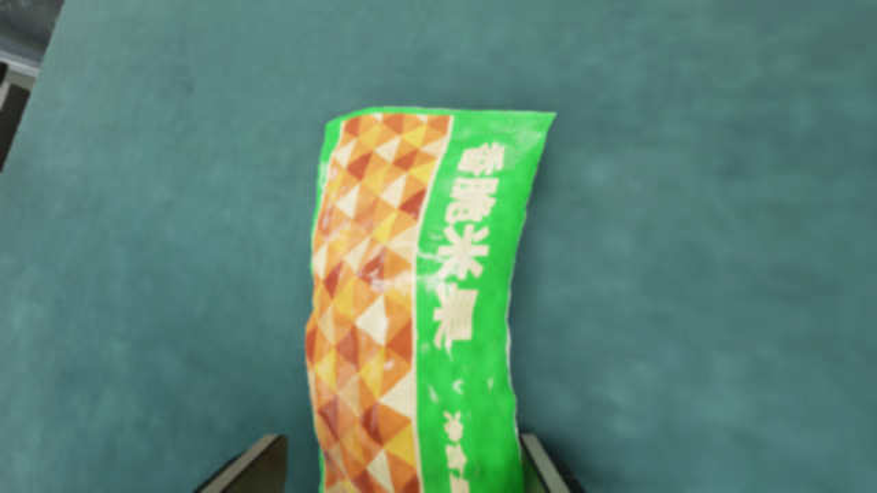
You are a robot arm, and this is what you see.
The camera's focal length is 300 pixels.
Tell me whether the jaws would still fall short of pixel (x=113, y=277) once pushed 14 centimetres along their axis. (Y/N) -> N
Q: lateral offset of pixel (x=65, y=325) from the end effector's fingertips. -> Roughly 23.2 centimetres to the left.
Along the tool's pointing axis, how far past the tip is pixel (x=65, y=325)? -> Something like 7.6 centimetres.
